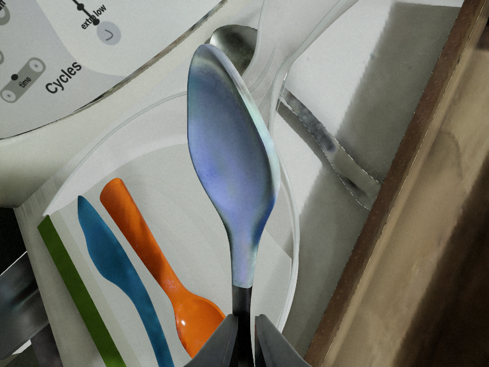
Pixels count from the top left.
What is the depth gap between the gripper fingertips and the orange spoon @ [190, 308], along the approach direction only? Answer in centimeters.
Close to 9.3 cm.
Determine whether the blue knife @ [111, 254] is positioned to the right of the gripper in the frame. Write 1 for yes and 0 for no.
0
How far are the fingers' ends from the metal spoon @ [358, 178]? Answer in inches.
5.7 in from the fingertips.
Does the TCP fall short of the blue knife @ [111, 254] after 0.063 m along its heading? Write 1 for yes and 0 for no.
1
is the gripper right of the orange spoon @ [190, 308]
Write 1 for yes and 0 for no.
1
